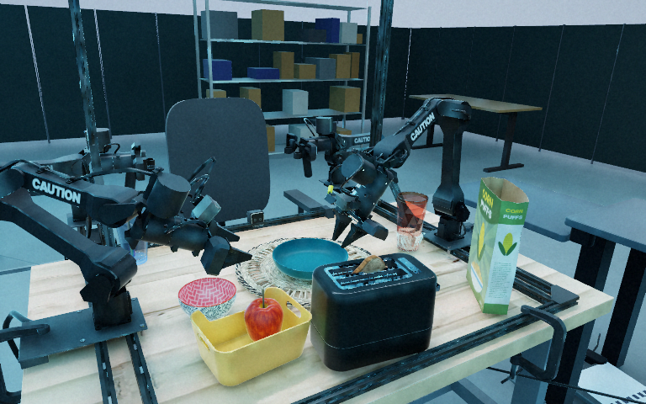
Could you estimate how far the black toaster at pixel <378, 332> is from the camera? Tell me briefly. Close to 0.793 meters.
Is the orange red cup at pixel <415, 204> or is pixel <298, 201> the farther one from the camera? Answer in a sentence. The farther one is pixel <298, 201>.
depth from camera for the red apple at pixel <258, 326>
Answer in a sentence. I'd estimate 0.830 meters.
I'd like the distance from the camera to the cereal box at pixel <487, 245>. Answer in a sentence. That's 0.983 meters.
